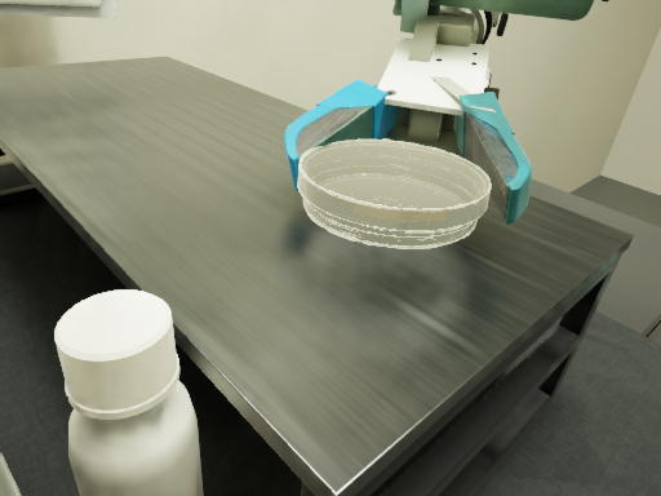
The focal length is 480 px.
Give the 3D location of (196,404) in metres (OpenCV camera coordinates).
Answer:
(-0.096, 0.112, 0.345)

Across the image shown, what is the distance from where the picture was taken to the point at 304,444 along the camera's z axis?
15.1 centimetres

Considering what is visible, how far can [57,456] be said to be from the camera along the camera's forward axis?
30.2cm

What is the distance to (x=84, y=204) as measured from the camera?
27.3 cm

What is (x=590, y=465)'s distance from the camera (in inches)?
12.98

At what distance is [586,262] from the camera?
0.871 ft

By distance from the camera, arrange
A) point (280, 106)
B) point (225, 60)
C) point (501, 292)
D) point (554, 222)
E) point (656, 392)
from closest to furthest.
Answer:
point (501, 292)
point (554, 222)
point (656, 392)
point (280, 106)
point (225, 60)

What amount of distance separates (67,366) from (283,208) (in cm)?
16.4

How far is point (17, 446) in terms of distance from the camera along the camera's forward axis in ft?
1.002

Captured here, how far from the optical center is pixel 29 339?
386 mm

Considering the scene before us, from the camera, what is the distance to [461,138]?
305 millimetres

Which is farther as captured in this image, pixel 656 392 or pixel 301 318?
pixel 656 392

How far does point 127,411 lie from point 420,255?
0.160 meters

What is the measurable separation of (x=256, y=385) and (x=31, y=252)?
16.79 inches

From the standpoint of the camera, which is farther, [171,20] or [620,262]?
[171,20]

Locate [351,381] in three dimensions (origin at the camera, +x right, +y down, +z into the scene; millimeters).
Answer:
(8, 49, 175)

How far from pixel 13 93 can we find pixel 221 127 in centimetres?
20.5
